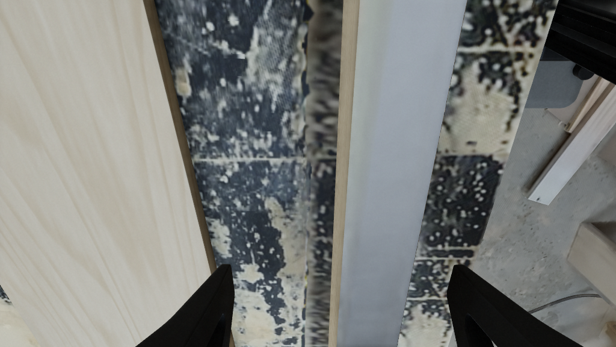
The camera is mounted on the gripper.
Q: The narrow pale slat at column 575, row 155 — depth?
A: Close to 1258 millimeters.
Q: How far is the narrow pale slat at column 575, row 155 from the thin wooden strip at column 603, row 84?
A: It's about 226 millimeters.
Q: camera to the thin wooden strip at column 603, row 84 distance pls
A: Close to 1159 millimeters.
